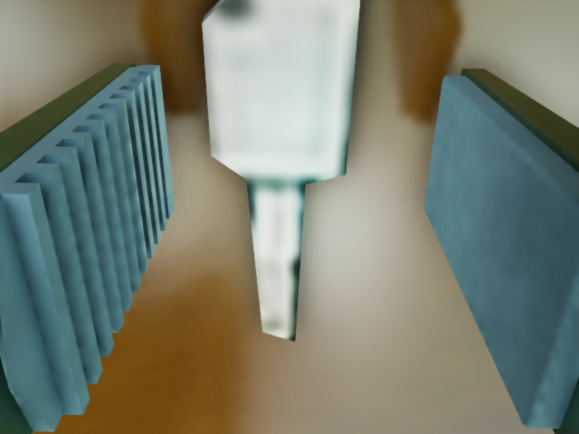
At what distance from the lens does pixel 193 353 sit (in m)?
0.15

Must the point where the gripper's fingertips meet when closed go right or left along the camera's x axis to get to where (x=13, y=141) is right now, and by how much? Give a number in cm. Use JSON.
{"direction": "left", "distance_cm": 2.7}

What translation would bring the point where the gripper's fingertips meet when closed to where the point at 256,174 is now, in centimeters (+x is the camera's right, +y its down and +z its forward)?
(-0.7, 0.4, 1.4)

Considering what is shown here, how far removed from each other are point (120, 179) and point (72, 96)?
0.47 inches

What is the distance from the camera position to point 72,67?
0.292ft

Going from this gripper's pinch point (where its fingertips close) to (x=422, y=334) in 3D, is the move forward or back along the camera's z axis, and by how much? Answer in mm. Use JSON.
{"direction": "forward", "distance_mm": 54}

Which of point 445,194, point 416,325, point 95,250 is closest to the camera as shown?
point 95,250

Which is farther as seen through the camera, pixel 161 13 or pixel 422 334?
pixel 422 334

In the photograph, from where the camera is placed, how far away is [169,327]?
13.9cm

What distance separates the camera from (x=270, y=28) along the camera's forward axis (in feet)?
0.26

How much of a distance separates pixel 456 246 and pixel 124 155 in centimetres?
4.5

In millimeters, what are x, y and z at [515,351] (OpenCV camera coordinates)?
(22, 13, 52)

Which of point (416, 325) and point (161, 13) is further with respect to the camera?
point (416, 325)

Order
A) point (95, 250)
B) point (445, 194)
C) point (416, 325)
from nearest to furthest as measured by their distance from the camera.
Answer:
point (95, 250), point (445, 194), point (416, 325)

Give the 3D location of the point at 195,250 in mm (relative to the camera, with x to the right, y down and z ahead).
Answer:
(-21, 8, 119)

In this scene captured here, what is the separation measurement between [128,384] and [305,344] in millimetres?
58

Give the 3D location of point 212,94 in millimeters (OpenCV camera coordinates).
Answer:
(-13, -20, 87)

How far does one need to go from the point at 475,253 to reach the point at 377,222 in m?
0.05

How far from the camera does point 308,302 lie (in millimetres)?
130

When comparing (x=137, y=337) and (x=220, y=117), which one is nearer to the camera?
(x=220, y=117)

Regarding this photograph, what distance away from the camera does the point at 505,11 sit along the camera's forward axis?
0.08 metres

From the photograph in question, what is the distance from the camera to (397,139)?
9.7 cm

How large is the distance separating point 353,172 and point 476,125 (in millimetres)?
40

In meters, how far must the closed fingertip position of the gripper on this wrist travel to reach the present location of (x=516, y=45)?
0.04

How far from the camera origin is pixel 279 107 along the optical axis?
89 millimetres

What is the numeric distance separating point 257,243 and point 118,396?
8.6 cm

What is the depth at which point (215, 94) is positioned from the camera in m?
0.09
